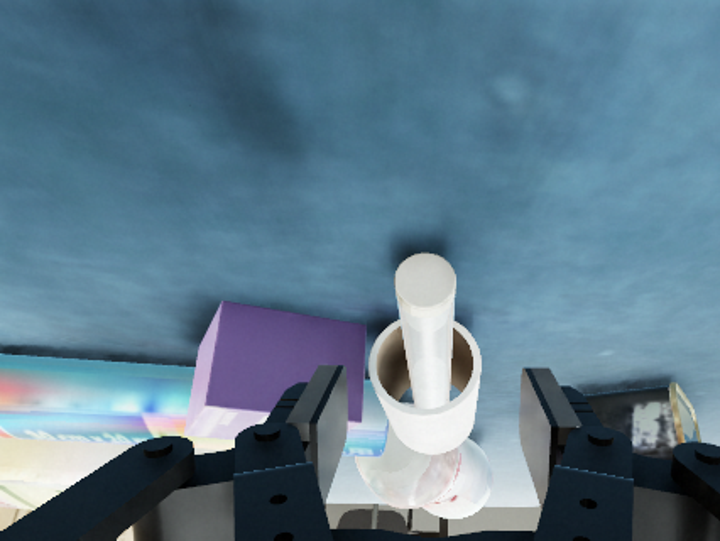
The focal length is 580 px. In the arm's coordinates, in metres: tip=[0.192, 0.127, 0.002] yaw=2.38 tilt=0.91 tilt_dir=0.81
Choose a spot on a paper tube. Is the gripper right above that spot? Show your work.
Paper tube: at (389, 384)
Spot straight below the gripper: (435, 207)
Error right in the picture ≈ -0.022 m
Error up in the picture ≈ -0.137 m
Picture right, in the arm's axes = (cos(yaw), sin(yaw)) = (cos(2.38), sin(2.38)) = (-0.724, 0.690)
Picture up, in the arm's axes = (-sin(yaw), cos(yaw)) = (-0.690, -0.724)
Move = error right · picture right + error up · picture up = -0.022 · (-0.724, 0.690) + (-0.137) · (-0.690, -0.724) = (0.110, 0.084) m
Goal = tip + move = (0.192, 0.127) + (0.110, 0.084) = (0.302, 0.211) m
Length of the move = √(0.110² + 0.084²) = 0.138 m
Lined up (within 0.02 m)? 0.138 ≥ 0.02, so no
